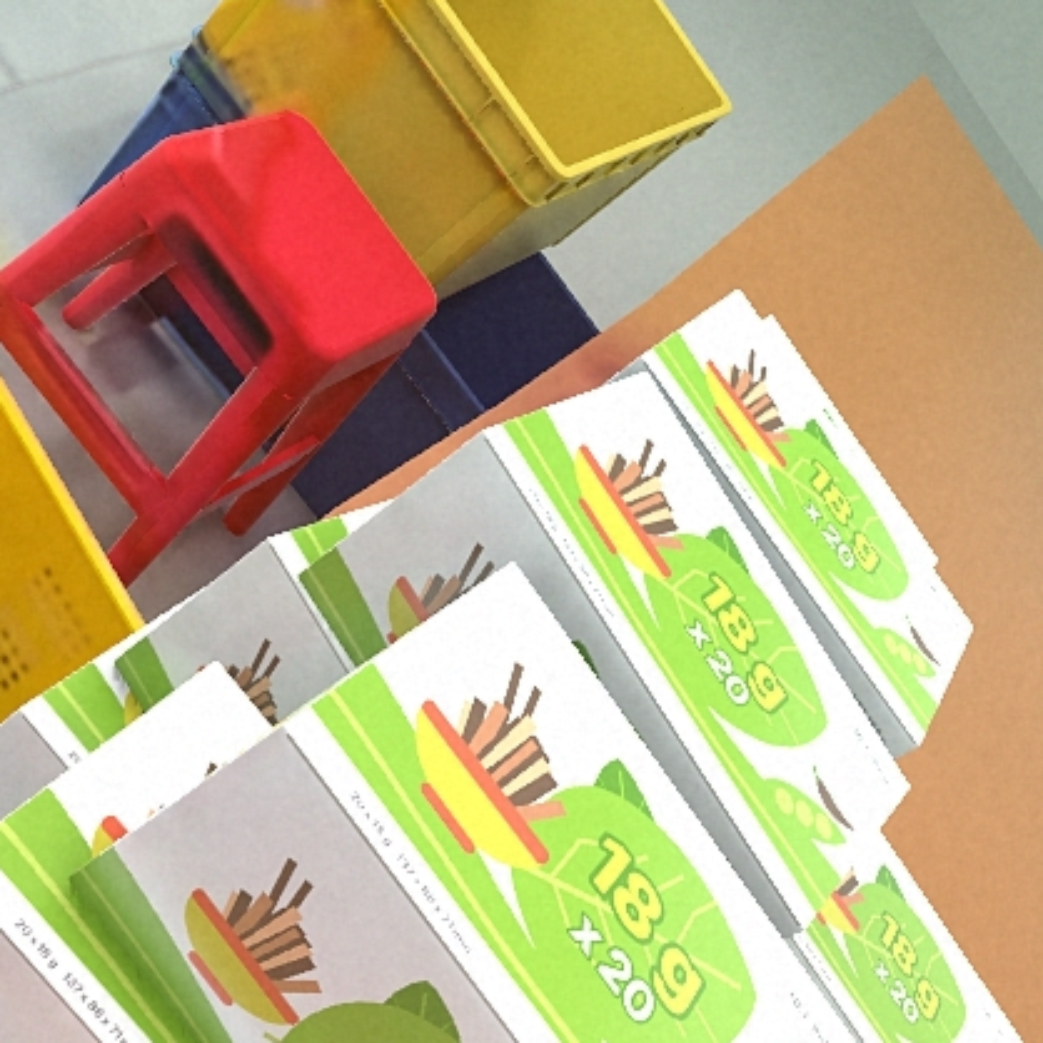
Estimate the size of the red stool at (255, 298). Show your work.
Physical size ≈ 38.2 cm
Opposite edges: (72, 433), (376, 210)
Size in pixels = √((376 - 72)² + (433 - 210)²) = 377 px
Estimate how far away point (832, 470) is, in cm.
49.9
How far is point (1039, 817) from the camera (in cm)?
164.1
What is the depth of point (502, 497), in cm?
36.3
